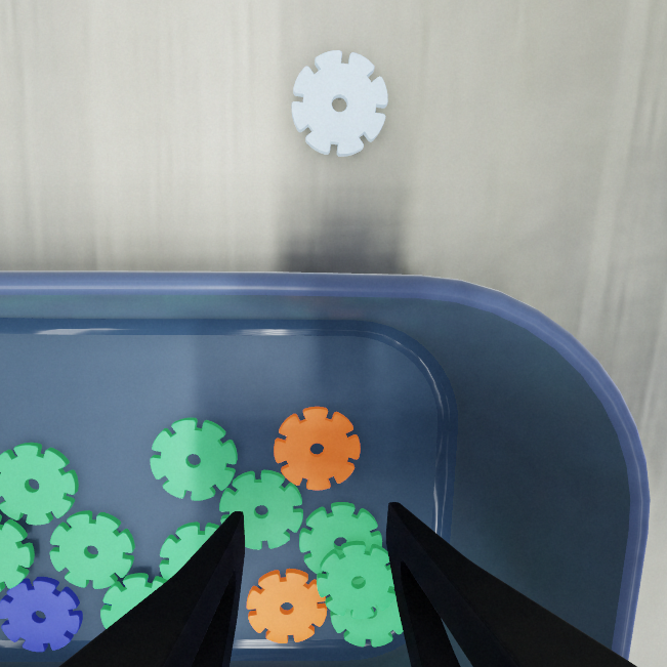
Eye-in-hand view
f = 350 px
I need to point straight at the orange block at (334, 436). How much left/right, how much up/down?
=> Right 8 millimeters, up 9 millimeters
How far left/right must the TCP travel to sit in line with the pale notched disc at (364, 92)?
=> Right 17 millimeters
How much reach is still needed along the approach axis to get level with the orange block at (334, 436)?
A. 33 millimeters
B. 18 millimeters
C. 62 millimeters
=> A
Measure the sideways offset of point (161, 381) from the jaws.
A. left 57 millimeters
B. right 57 millimeters
=> A
Sighting down the gripper, is point (98, 328) within 47 millimeters of that line?
A. No
B. Yes
=> A
Along the approach axis, how far is the pale notched disc at (364, 92) ahead of the jaws?
A. 52 millimeters
B. 94 millimeters
C. 170 millimeters
D. 308 millimeters
=> A
